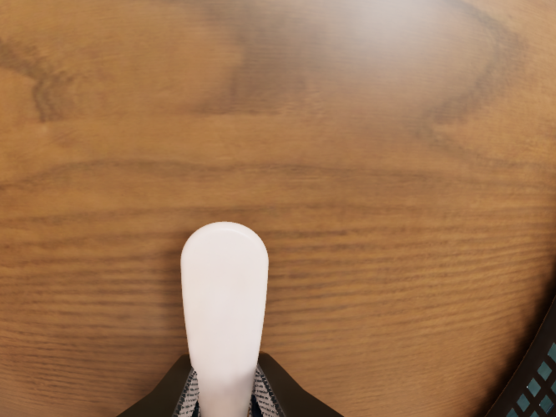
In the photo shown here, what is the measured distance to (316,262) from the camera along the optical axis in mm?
126

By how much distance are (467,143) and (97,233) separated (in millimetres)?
142

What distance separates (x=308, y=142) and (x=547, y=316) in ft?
0.556

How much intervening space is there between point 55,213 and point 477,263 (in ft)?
0.569

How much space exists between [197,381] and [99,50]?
10.7 centimetres

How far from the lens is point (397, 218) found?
0.125m

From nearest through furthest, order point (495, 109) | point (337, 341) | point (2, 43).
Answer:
point (2, 43)
point (495, 109)
point (337, 341)

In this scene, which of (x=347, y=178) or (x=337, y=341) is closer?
(x=347, y=178)

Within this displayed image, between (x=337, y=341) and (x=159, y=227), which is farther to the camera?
(x=337, y=341)

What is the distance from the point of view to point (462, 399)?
6.76 inches

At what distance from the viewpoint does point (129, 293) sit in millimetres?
121

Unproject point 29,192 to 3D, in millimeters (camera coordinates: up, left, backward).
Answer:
(5, 90, -103)

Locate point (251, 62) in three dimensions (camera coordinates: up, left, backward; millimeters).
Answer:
(45, 7, -101)

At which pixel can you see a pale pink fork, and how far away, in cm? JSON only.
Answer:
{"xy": [215, 336], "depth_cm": 8.8}

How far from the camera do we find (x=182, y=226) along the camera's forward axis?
0.377ft

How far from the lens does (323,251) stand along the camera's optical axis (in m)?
0.125

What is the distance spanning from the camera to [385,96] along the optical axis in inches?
4.32

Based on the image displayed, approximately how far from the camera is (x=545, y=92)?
0.117 metres
